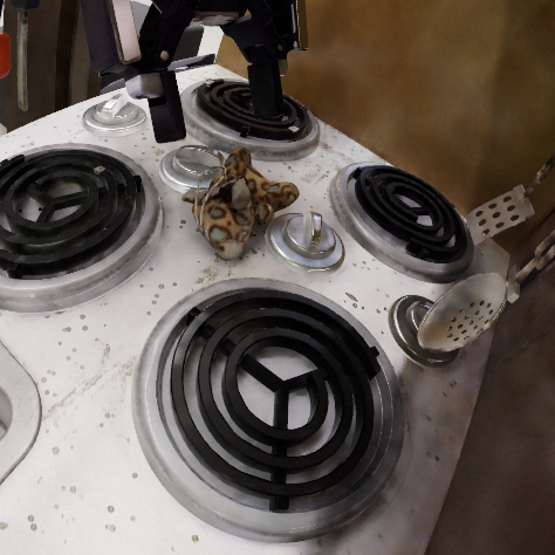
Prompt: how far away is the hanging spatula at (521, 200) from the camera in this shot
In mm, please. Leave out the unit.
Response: 194

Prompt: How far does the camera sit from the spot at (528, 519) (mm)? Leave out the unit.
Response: 105

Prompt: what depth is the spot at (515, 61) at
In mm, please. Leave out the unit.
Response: 263

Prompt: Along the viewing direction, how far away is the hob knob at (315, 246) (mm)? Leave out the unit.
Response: 240

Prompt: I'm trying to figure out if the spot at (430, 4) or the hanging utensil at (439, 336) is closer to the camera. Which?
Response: hanging utensil at (439, 336)

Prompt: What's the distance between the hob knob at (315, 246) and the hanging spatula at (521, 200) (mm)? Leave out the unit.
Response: 124

